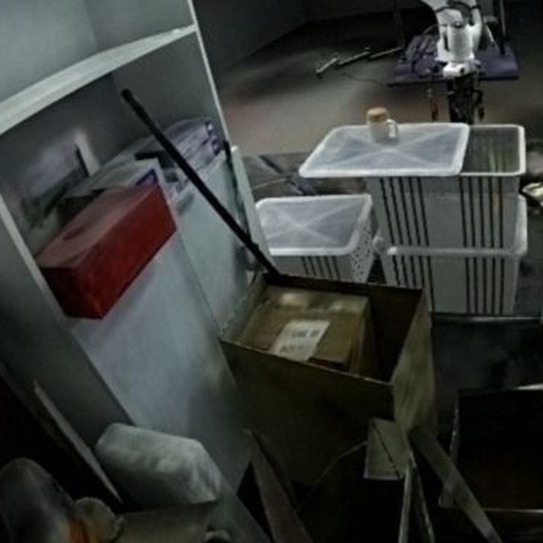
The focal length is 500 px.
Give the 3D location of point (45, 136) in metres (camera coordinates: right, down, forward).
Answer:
(-0.640, -0.363, 1.267)

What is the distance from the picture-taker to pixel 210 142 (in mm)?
1446

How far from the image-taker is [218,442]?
1.398 m

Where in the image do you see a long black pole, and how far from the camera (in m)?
[146, 120], 1.073 m

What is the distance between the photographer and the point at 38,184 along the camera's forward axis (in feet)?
4.125

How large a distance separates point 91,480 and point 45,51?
4.290 feet

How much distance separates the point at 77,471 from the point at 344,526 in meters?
0.820

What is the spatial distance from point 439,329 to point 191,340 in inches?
39.31

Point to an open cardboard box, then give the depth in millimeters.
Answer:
(337, 524), 1104 millimeters

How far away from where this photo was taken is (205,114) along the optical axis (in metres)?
1.461

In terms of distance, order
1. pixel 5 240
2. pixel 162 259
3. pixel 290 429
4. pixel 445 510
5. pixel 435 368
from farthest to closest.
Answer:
pixel 435 368 → pixel 290 429 → pixel 162 259 → pixel 445 510 → pixel 5 240

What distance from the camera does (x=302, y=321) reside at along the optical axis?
1264 millimetres

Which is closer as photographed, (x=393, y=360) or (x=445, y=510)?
(x=445, y=510)

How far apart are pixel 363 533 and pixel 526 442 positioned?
22.22 inches

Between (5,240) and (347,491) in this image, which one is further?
(347,491)

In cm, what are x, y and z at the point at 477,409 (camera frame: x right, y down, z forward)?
(57.9, 40.3, 130.7)

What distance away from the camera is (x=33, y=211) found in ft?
4.096

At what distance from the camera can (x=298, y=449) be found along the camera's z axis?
1335mm

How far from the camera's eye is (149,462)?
3.074 feet
